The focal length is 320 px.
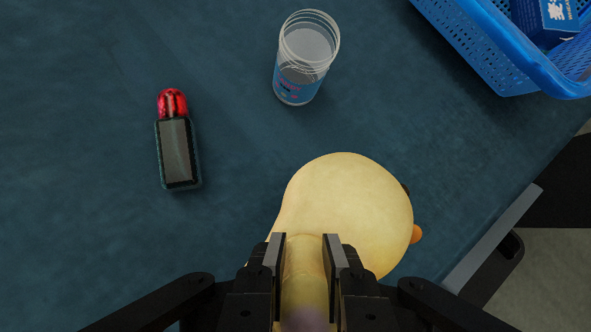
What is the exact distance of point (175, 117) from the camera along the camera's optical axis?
33.0 cm

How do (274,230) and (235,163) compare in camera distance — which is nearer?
(274,230)

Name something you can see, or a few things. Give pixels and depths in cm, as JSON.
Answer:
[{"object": "red-tipped container", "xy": [171, 160], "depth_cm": 32.1}, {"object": "plastic jar", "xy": [293, 83], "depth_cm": 32.7}]

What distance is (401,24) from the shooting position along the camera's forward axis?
431 mm

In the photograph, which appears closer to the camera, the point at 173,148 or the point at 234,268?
the point at 173,148

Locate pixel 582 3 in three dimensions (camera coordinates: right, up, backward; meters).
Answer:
(0.427, 0.242, -0.482)

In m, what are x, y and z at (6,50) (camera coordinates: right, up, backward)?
(-0.315, 0.126, -0.353)

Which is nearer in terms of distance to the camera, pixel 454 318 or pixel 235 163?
pixel 454 318

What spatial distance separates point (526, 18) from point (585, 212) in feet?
1.458

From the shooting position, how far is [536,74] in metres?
0.331

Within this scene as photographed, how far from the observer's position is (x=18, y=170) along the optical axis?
333 mm

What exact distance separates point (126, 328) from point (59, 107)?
359mm

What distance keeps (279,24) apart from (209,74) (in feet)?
0.359

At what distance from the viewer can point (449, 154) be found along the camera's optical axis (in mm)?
406

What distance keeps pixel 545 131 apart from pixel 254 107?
387mm

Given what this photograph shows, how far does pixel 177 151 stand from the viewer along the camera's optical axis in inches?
12.74

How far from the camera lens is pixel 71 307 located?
0.318 m

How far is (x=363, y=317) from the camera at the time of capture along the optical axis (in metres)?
0.078
